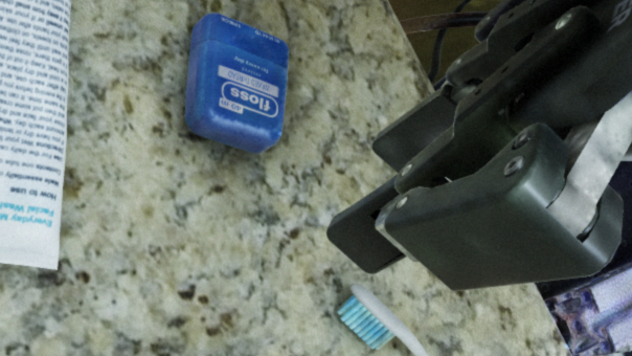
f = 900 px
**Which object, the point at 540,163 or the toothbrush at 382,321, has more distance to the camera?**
toothbrush at 382,321

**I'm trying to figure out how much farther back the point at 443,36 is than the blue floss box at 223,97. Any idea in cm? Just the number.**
37.9

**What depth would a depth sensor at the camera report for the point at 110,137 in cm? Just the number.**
34.0

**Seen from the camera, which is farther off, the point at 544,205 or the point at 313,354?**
point at 313,354

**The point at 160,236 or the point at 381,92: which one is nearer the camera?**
point at 160,236

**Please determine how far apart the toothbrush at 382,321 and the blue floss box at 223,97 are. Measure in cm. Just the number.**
11.0

